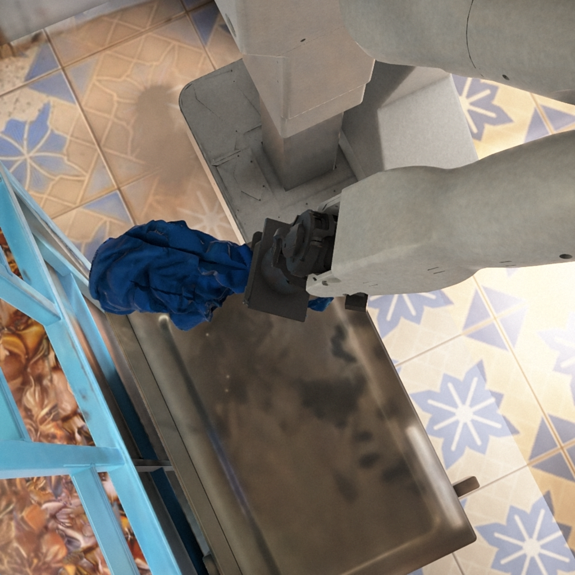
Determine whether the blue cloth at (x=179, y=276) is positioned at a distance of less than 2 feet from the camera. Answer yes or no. No
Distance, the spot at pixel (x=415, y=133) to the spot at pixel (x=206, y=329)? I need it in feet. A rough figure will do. 3 feet
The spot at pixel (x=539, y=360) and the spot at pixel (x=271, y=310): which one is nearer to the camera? The spot at pixel (x=271, y=310)
